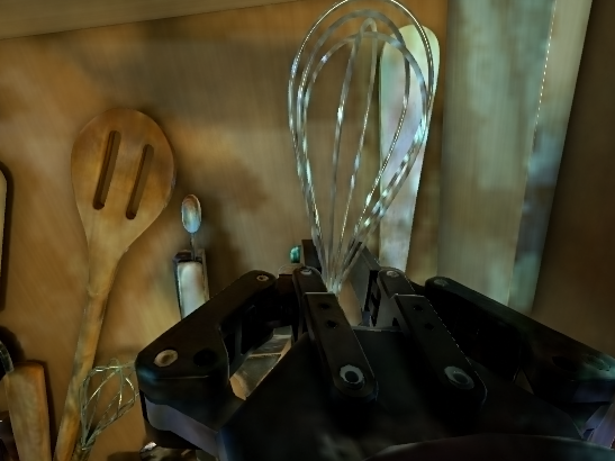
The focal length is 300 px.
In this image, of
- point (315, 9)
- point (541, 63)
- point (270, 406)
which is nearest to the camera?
point (270, 406)

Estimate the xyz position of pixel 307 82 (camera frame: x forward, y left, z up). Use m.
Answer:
(0.184, 0.001, 0.091)

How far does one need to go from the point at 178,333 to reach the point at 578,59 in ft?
0.653

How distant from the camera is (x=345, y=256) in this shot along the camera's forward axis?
16.4cm

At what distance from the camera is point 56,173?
171 mm

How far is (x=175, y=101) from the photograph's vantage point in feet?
0.563

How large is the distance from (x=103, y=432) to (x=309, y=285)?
0.885 feet

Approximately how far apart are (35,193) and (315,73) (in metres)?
0.180

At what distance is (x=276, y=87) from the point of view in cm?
18.1

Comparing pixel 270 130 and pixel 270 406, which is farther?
pixel 270 130

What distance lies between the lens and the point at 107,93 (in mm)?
163

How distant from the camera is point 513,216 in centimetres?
17.2

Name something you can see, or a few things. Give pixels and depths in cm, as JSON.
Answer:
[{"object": "wooden handled utensil", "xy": [34, 412], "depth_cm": 21.0}, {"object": "wooden slotted spoon", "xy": [108, 229], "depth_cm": 17.6}]

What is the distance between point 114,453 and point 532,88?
403 millimetres

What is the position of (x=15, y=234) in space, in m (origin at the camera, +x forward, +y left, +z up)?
(0.178, 0.185, -0.003)

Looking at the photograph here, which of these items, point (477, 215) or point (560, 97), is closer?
point (560, 97)

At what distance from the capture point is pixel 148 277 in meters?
0.207

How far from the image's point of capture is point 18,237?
0.179m
